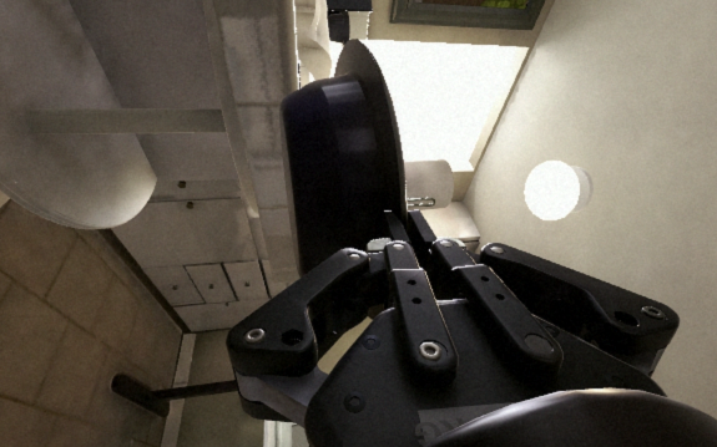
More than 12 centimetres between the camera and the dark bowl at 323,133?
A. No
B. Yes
B. Yes
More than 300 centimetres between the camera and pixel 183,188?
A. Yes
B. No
B. No
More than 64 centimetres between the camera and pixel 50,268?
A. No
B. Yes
B. Yes
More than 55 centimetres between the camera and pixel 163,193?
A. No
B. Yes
B. Yes
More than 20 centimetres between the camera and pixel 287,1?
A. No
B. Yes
B. Yes
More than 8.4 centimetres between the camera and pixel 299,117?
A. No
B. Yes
B. Yes
